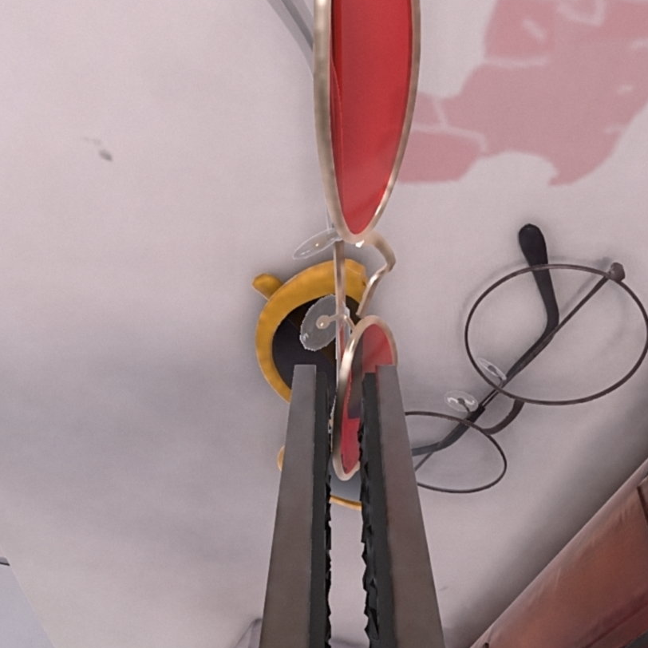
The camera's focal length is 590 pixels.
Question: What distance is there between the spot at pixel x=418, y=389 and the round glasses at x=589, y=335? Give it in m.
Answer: 0.068 m

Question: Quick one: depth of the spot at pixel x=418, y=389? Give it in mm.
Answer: 220 mm

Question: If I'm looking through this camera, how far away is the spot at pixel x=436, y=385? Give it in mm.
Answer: 217 mm

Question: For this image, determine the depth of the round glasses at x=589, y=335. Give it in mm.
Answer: 173 mm

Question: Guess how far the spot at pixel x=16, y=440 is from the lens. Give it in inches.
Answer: 11.2 in

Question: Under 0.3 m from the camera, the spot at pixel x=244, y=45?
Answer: yes

